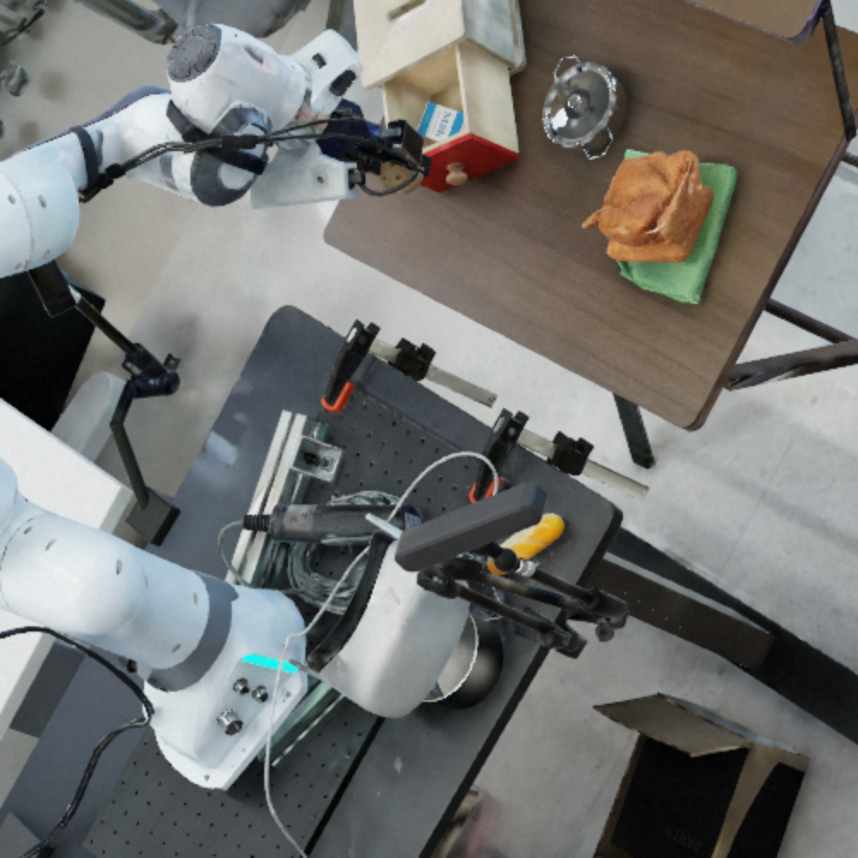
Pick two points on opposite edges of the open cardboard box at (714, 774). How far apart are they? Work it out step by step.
Actual size ≈ 21.4 cm
Edges: (625, 774), (804, 774)
Apparent size = 804 - 625 = 179 px
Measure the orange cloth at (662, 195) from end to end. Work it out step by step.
Actual size ≈ 13.7 cm
Edges: (622, 260), (691, 151)
Apparent size = sqrt((691 - 622)^2 + (260 - 151)^2) = 129 px
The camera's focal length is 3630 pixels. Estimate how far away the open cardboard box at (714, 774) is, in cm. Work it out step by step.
Distance from the camera = focal length * actual size / apparent size = 3630 * 21.4 / 179 = 434.0 cm
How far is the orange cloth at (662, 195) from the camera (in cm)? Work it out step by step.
Distance from the camera = focal length * actual size / apparent size = 3630 * 13.7 / 129 = 385.5 cm
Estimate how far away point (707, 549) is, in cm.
457.1
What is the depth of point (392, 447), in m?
3.984
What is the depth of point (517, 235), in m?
3.992
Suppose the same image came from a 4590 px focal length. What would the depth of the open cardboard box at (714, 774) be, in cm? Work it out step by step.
Distance from the camera = focal length * actual size / apparent size = 4590 * 21.4 / 179 = 548.7 cm
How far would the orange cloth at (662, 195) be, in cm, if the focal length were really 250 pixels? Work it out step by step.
Distance from the camera = focal length * actual size / apparent size = 250 * 13.7 / 129 = 26.6 cm
